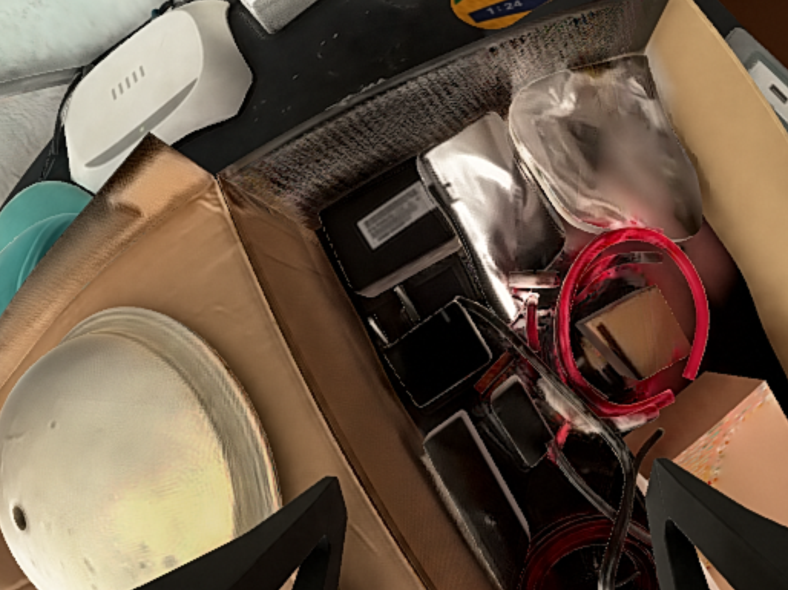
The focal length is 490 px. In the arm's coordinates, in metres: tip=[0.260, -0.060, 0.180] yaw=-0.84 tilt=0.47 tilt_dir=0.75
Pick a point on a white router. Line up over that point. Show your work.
White router: pixel (157, 65)
Going straight down, the gripper lands at: (495, 405)
Gap right in the image ≈ -0.243 m
Gap up in the image ≈ 0.243 m
Image right, in the arm's axes = (cos(yaw), sin(yaw)) = (cos(-0.84), sin(-0.84)) = (0.667, -0.745)
Image up, in the arm's axes = (-sin(yaw), cos(yaw)) = (0.745, 0.667)
Move = gap right × image right + gap up × image up = -0.243 × (0.667, -0.745) + 0.243 × (0.745, 0.667) = (0.019, 0.343) m
Target = tip + move = (0.260, -0.060) + (0.019, 0.343) = (0.279, 0.283) m
Length of the move = √(0.019² + 0.343²) = 0.344 m
Lined up before moving (within 0.02 m)? 0.344 ≥ 0.02, so no
